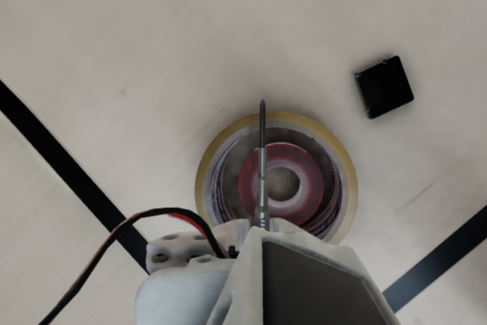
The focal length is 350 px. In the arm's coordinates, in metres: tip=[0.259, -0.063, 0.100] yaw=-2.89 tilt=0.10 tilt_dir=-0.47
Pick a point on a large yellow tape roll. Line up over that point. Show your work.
Large yellow tape roll: at (331, 232)
Going straight down, the gripper lands at: (247, 204)
Gap right in the image ≈ 0.051 m
Gap up in the image ≈ -0.009 m
Image right, in the arm's axes = (cos(yaw), sin(yaw)) = (cos(-2.89), sin(-2.89)) = (-0.969, -0.249)
Image up, in the arm's axes = (-sin(yaw), cos(yaw)) = (0.249, -0.969)
Move = gap right × image right + gap up × image up = 0.051 × (-0.969, -0.249) + (-0.009) × (0.249, -0.969) = (-0.052, -0.004) m
New position = tip + move = (0.259, -0.063) + (-0.052, -0.004) = (0.207, -0.067) m
Distance to move = √((-0.052)² + (-0.004)²) = 0.052 m
Lined up before the move (within 0.02 m)? 0.052 ≥ 0.02, so no
